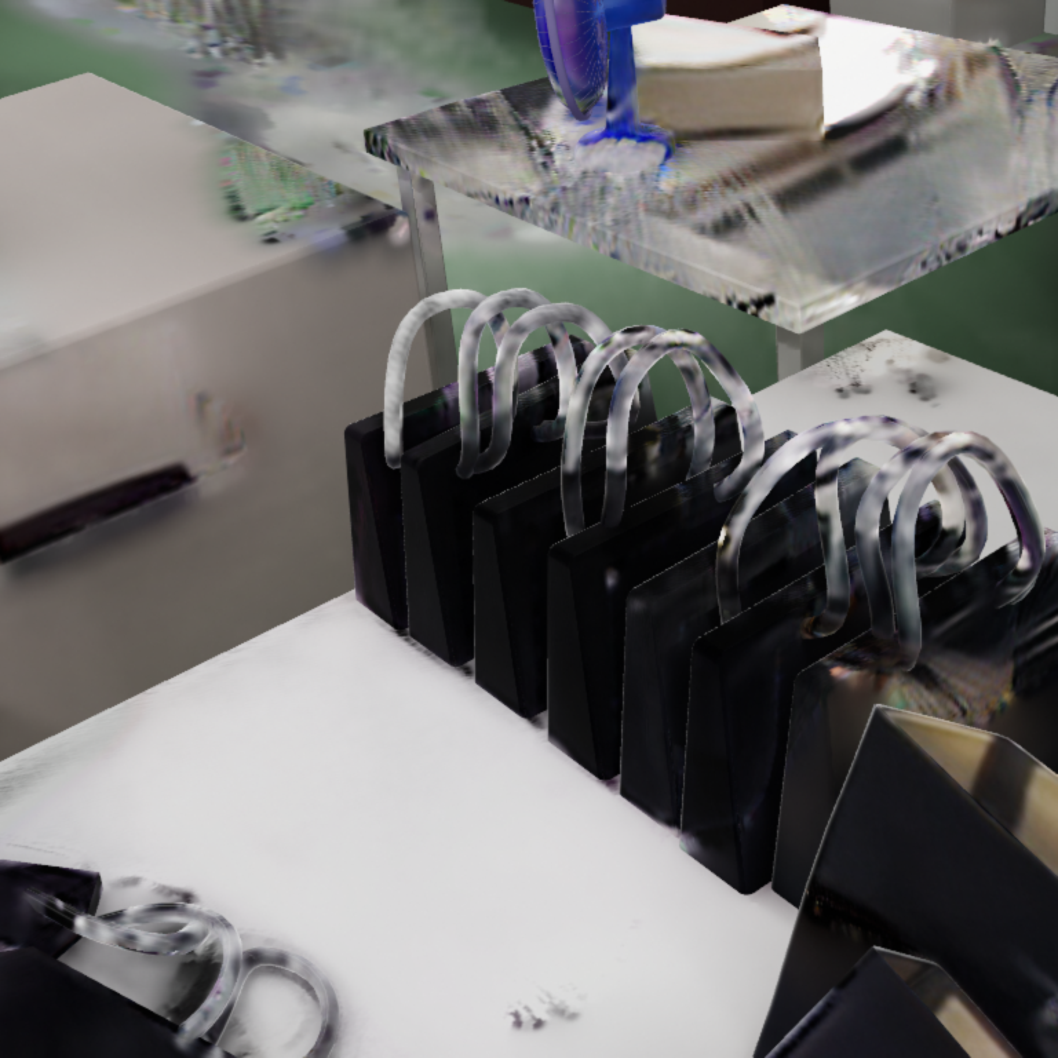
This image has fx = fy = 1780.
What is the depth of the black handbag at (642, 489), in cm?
124.4
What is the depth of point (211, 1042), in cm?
108.6
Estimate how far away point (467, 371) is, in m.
1.314
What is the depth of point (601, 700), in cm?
124.1
